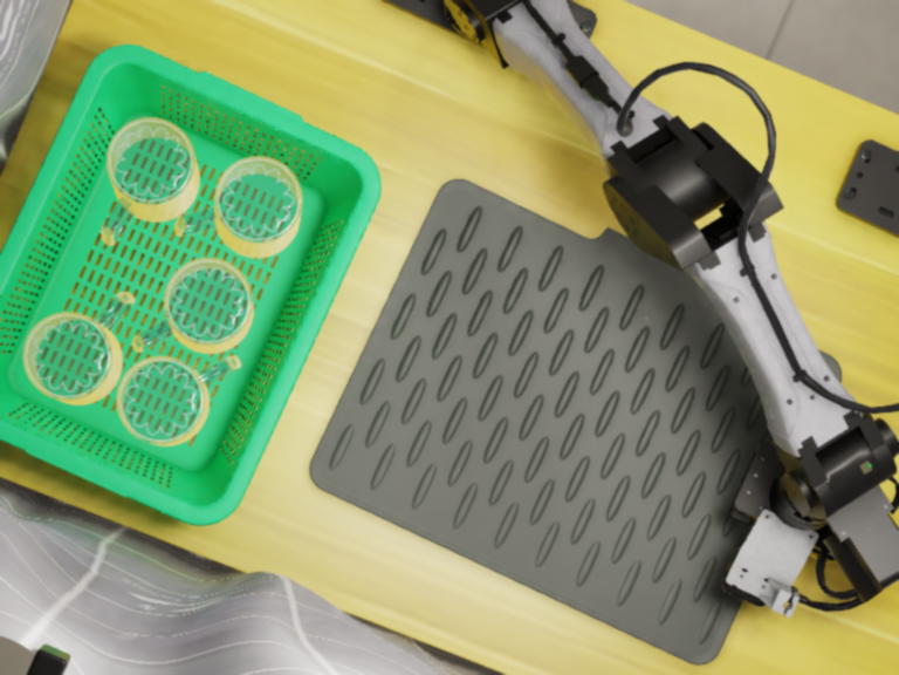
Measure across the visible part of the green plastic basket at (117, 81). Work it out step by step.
Real size ~ 35.0 cm
Edge pixels: (76, 475), (251, 92)
Size in pixels = sqrt((251 - 76)**2 + (475 - 92)**2) = 421 px
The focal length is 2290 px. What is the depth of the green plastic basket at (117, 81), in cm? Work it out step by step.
Depth = focal length * real size / size in pixels = 2290 * 35.0 / 421 = 190.4 cm
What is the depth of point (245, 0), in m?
2.023
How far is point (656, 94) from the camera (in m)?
2.054
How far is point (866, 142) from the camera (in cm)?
205.5
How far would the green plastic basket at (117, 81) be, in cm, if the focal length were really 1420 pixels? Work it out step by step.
Depth = focal length * real size / size in pixels = 1420 * 35.0 / 421 = 118.1 cm
